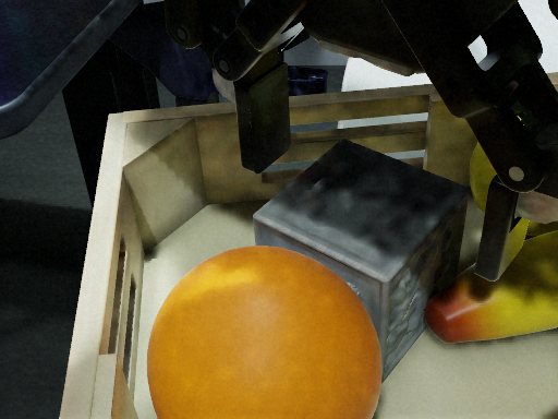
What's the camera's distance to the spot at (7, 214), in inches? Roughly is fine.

It's 59 inches away.

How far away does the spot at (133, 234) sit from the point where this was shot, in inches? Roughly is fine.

I'd estimate 11 inches.

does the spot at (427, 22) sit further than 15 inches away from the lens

nope

